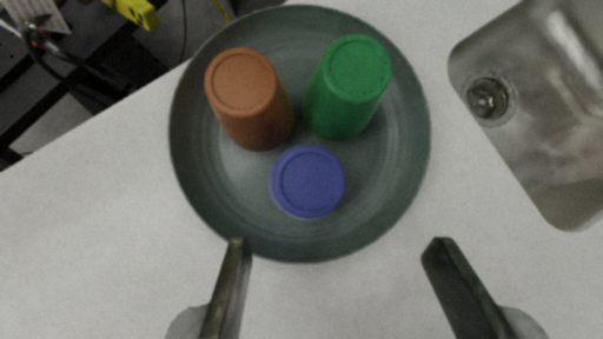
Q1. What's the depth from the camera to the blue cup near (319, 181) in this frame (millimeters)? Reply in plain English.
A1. 141 mm.

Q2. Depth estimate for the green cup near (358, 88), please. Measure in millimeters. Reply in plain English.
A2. I'd say 145 mm.

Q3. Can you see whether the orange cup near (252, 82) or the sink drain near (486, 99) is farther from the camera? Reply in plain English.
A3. That's the sink drain.

